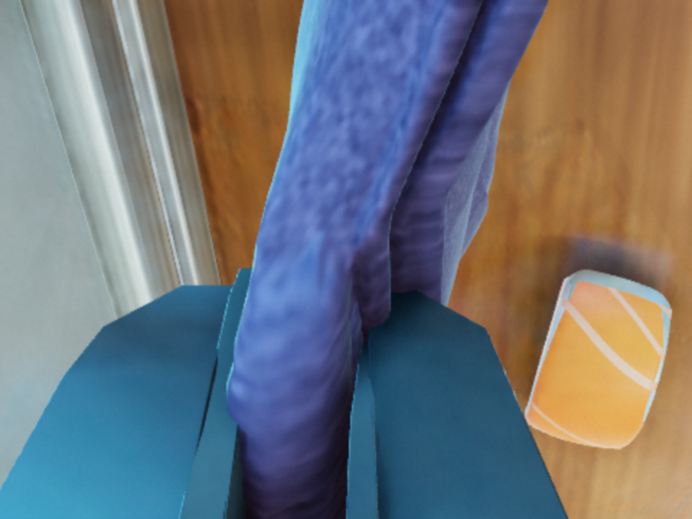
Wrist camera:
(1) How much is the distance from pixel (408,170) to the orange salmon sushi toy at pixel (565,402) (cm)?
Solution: Approximately 16.2 cm.
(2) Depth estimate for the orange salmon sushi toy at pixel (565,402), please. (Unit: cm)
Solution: Approximately 22.4 cm.
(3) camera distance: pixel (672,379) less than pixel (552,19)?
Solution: Nope.
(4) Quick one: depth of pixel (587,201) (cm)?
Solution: Approximately 22.4 cm.
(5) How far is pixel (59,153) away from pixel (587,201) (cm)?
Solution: Approximately 12.4 cm.
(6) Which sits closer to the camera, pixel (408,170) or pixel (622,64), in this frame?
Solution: Pixel (408,170).
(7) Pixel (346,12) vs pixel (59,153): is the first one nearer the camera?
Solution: Yep.
